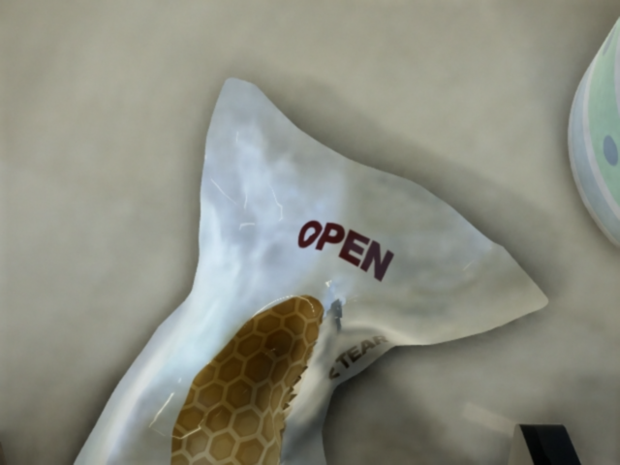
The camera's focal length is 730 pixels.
How much should the hand move in the plane at right angles to the fingers to point right at the surface at (139, 333)? Round it. -> Left 1 inch, up 0 inches.
What's the sideways correction so the jaws line up with the surface at (417, 362)? Round it. -> Right 1 inch.
To line the hand up with the surface at (186, 203), how far left or right, and how far up or down? Round it. -> Left 1 inch, up 1 inch.
How far is the surface at (186, 203) in front of your fingers, counting only the direction they point? Round it. -> 1 inch.
